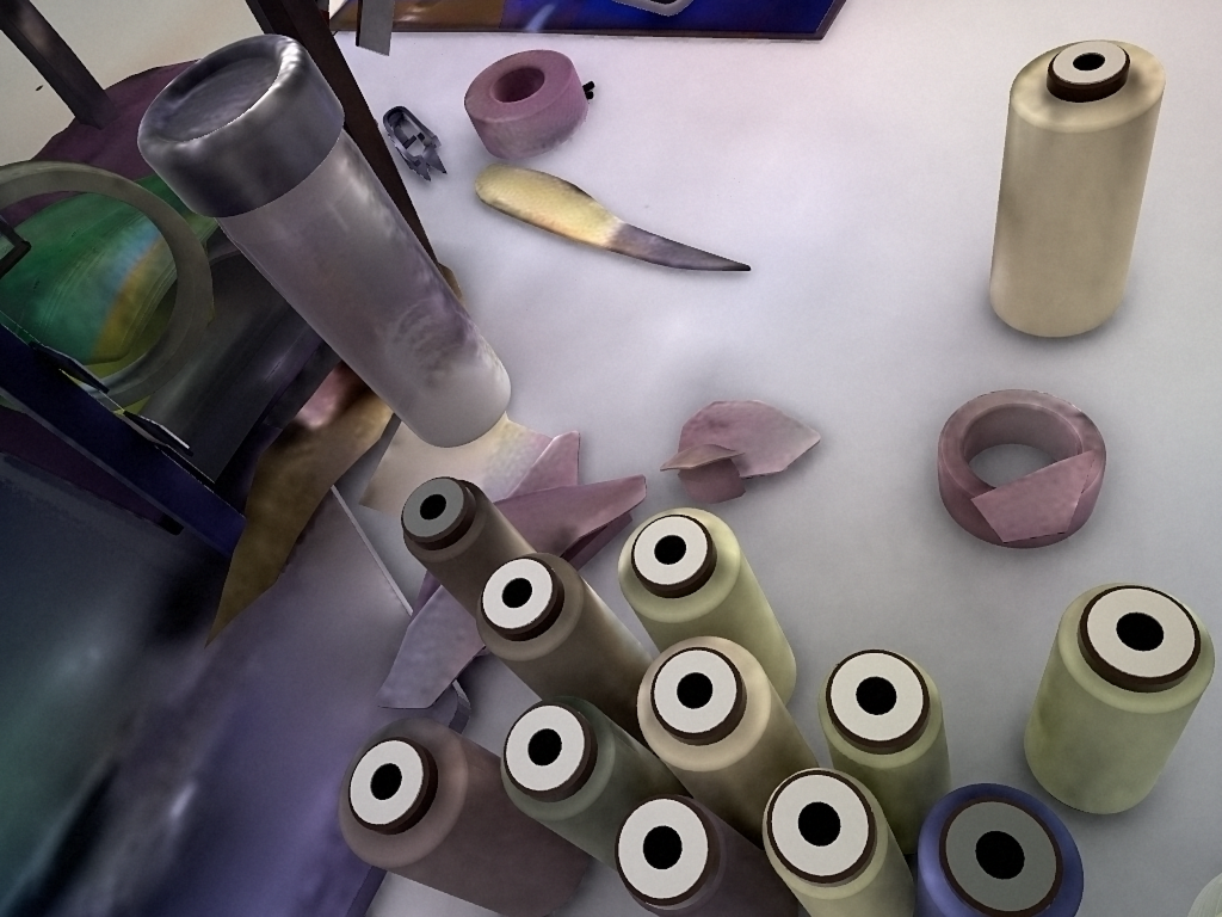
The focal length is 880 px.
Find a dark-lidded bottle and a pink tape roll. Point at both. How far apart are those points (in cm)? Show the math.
Dark-lidded bottle: at (338, 239), depth ≈ 36.9 cm
Pink tape roll: at (516, 109), depth ≈ 60.2 cm
Difference across the image ≈ 15.6 cm
Depth difference = 60.2 - 36.9 = 23.3 cm
Straight-line distance = √(difference across the image² + depth difference²) = √(15.6² + 23.3²) = 28.0 cm
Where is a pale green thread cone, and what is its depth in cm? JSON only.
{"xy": [1158, 660], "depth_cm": 21.8}
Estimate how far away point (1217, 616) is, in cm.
32.9
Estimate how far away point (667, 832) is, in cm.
23.6
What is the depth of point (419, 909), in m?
0.36
